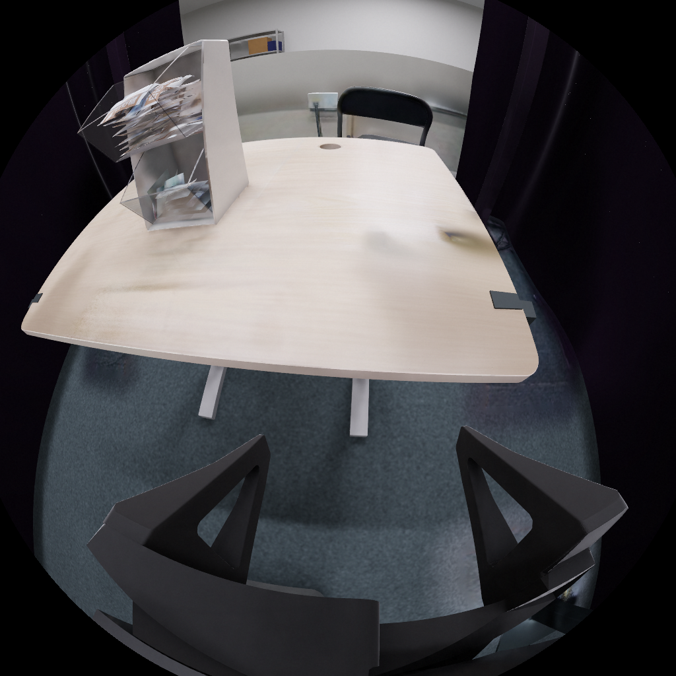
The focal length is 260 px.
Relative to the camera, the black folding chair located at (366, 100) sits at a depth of 0.805 metres.
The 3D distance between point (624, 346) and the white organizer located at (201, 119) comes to 1.393 metres.
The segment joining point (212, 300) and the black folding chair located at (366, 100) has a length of 1.213 metres.
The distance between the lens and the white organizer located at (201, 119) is 0.191 metres.
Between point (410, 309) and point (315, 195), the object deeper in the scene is point (315, 195).
